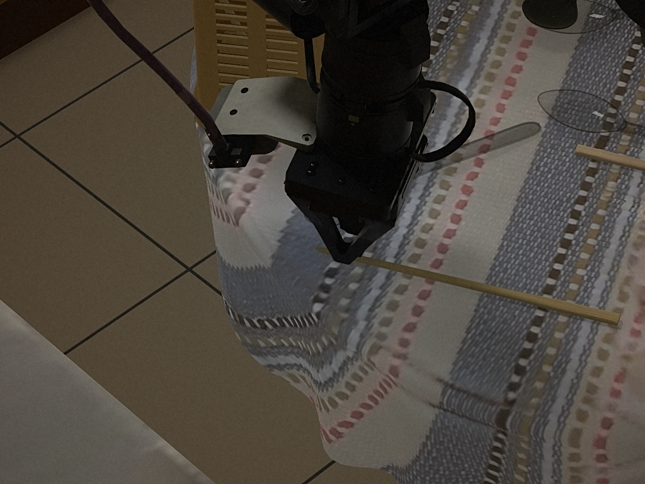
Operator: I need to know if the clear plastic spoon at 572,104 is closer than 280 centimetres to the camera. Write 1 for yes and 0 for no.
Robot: 1
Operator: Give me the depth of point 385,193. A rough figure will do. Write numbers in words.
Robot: one hundred thirty-one centimetres
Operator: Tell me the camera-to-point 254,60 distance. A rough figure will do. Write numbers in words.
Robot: one hundred forty-four centimetres
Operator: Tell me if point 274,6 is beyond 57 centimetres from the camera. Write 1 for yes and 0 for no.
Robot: 1
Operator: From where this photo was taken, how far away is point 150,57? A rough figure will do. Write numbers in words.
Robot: one hundred thirty centimetres
